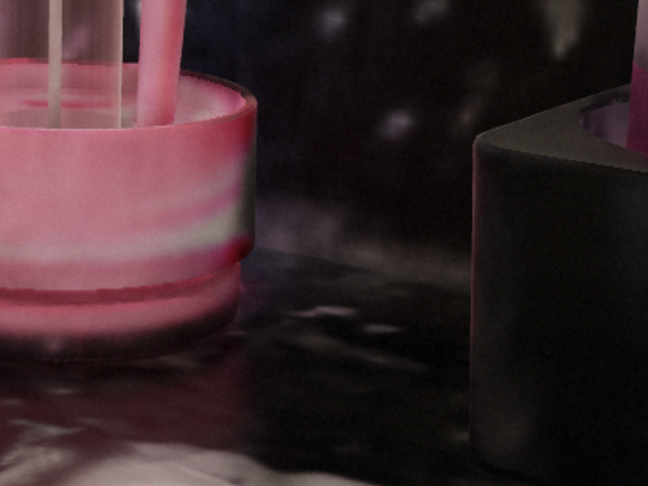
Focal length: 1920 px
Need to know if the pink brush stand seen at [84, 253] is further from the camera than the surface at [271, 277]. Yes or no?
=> No
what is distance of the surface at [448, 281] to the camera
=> 18.6 inches
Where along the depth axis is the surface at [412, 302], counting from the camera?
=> 18.0 inches
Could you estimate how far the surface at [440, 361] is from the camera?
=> 16.4 inches
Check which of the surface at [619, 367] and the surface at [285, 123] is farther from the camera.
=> The surface at [285, 123]
